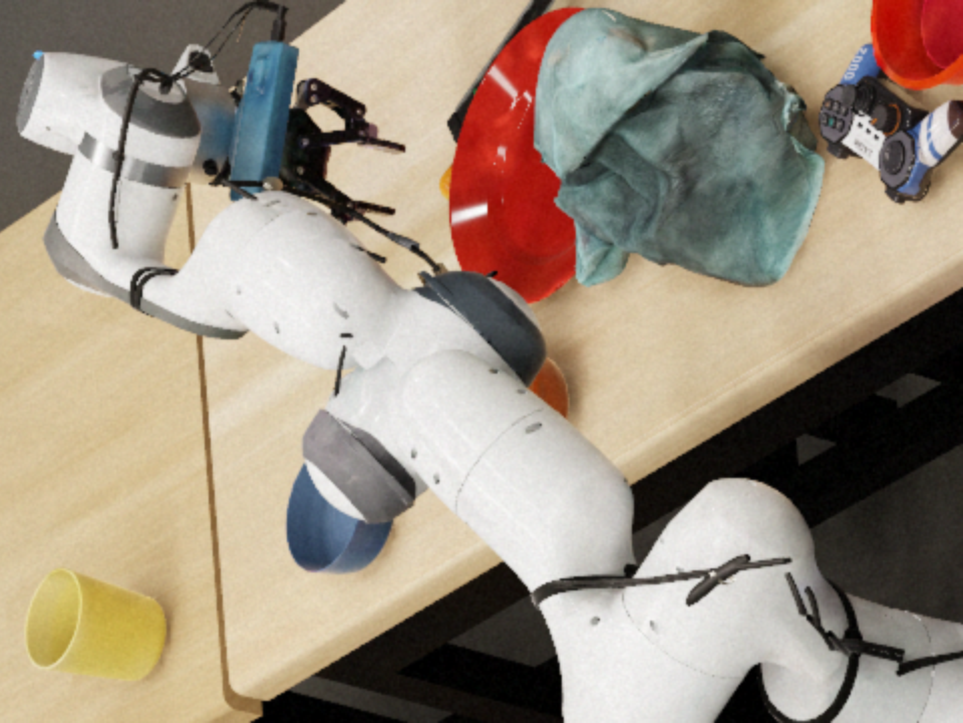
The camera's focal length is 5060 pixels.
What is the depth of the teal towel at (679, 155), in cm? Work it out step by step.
Real size ≈ 19.5 cm
Opposite edges: (679, 28), (679, 267)
Size in pixels = 267 − 28 = 239 px
Distance from the camera = focal length × real size ÷ size in pixels = 5060 × 19.5 ÷ 239 = 412.8 cm
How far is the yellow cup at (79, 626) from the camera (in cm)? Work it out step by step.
Real size ≈ 13.2 cm
Opposite edges: (28, 609), (160, 653)
Size in pixels = √((160 − 28)² + (653 − 609)²) = 139 px
Distance from the camera = focal length × real size ÷ size in pixels = 5060 × 13.2 ÷ 139 = 480.5 cm
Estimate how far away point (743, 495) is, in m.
3.71
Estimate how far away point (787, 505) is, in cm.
372.5
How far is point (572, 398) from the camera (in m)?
4.24
